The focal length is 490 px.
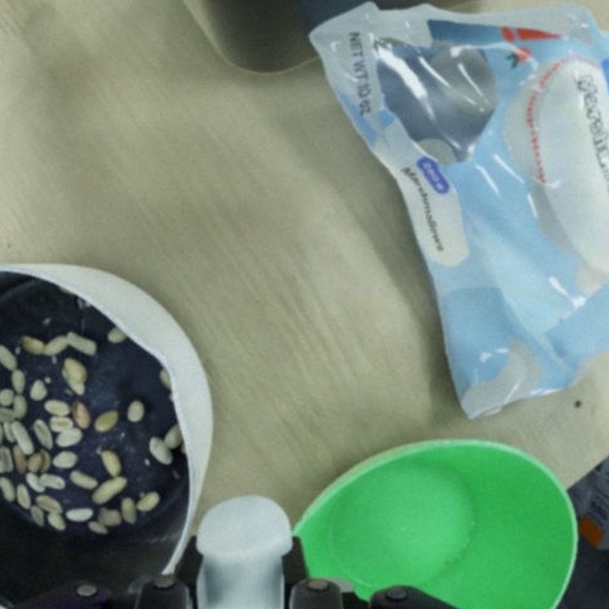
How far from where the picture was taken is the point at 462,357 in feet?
0.754

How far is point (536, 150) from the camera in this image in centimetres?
17.8

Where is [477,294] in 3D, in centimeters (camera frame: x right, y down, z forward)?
(7.7, -0.5, 21.0)

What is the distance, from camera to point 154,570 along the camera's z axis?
0.185m

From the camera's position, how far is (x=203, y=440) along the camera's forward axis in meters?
0.198

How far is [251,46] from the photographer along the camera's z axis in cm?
18.6

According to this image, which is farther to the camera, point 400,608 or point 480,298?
point 480,298

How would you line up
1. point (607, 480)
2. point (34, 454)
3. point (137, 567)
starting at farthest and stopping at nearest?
point (607, 480), point (34, 454), point (137, 567)

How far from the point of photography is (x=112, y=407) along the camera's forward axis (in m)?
0.242

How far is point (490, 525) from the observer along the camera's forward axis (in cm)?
25.2

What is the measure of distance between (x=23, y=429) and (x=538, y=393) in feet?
0.891

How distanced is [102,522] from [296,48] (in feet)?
0.860

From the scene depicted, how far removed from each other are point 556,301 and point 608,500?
16.17 inches

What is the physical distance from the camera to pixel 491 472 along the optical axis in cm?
23.7

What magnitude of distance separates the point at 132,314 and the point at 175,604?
11.8 cm

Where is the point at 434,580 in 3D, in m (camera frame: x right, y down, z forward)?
(0.084, 0.166, 0.261)
